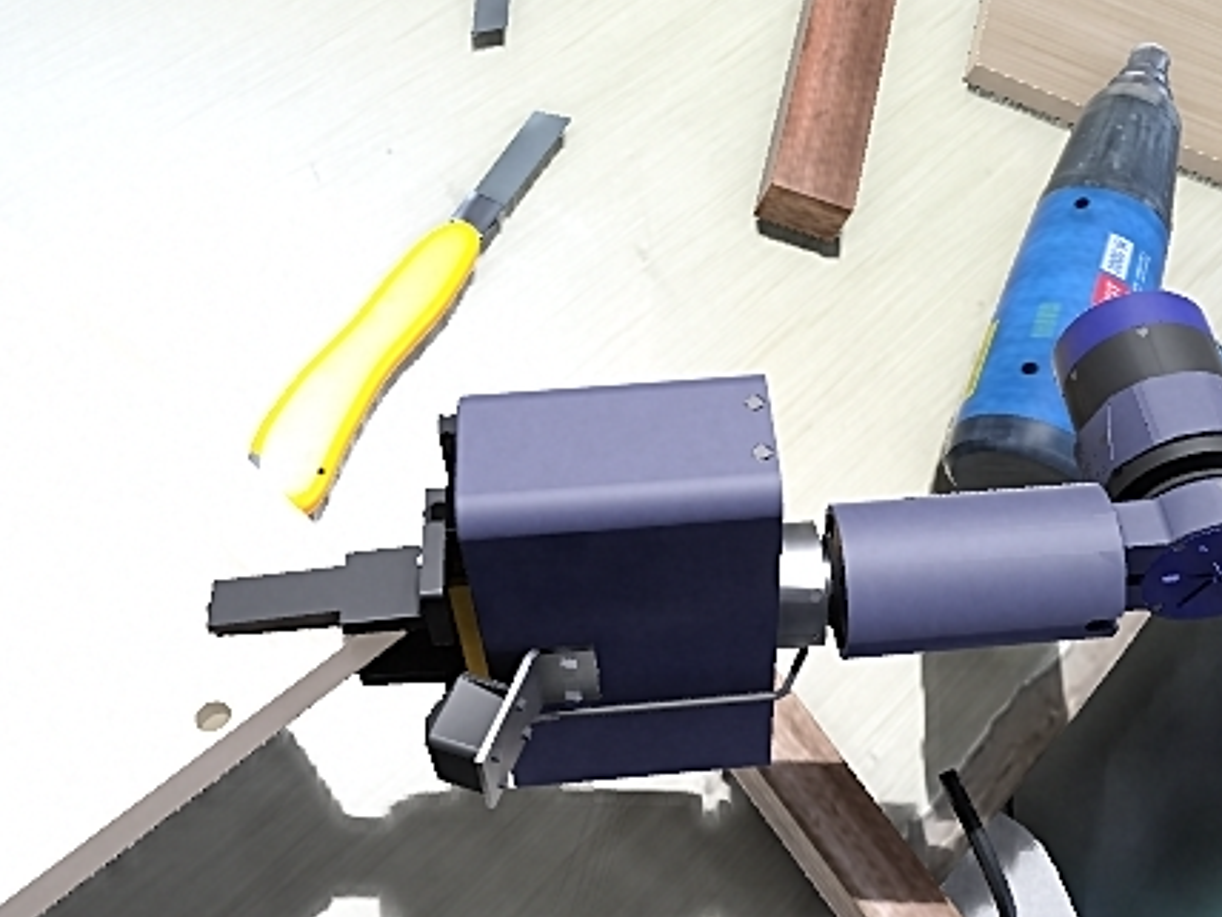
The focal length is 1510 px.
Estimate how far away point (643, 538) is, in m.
0.39
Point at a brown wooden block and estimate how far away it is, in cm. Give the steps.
Position in the image: (840, 849)
Endpoints: (814, 885), (893, 826)
Size in the image = sqrt((893 - 814)^2 + (885 - 826)^2) = 99 px
Actual size ≈ 3.9 cm
Distance = focal length * actual size / size in the image = 1510 * 3.9 / 99 = 59.5 cm
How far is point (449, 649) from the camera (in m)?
0.45
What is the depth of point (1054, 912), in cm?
116.7
